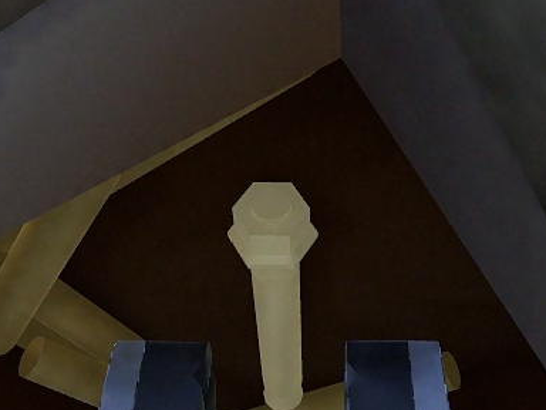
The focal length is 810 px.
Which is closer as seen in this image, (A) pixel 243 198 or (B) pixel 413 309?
(A) pixel 243 198

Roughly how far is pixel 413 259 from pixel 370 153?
2.8 cm

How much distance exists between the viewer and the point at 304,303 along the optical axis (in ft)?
0.499

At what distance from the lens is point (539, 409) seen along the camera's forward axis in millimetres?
154

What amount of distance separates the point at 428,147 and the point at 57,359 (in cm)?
9.3

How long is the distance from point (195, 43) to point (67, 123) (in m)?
0.017

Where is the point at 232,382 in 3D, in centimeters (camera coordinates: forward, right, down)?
(17.6, -0.9, 3.8)

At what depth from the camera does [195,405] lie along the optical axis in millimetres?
117

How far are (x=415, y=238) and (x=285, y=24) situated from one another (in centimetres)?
7.3

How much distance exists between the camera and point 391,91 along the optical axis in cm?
7.2

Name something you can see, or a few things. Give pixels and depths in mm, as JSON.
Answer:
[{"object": "cylindrical rod", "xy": [53, 359], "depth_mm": 146}, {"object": "beige bolt", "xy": [279, 335], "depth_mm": 143}, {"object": "cream hexagonal fastener", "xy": [272, 252], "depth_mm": 122}]

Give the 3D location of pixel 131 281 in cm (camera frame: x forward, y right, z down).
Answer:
(14.8, -2.6, 1.4)

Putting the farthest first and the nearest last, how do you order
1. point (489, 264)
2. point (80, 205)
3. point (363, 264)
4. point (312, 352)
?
point (312, 352)
point (363, 264)
point (80, 205)
point (489, 264)

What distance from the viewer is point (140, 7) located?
0.296 feet

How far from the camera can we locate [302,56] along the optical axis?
6.5 cm

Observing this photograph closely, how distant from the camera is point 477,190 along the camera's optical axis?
3.64 inches

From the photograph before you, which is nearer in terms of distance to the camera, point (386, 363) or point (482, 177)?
point (482, 177)

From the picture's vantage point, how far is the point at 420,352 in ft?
0.403
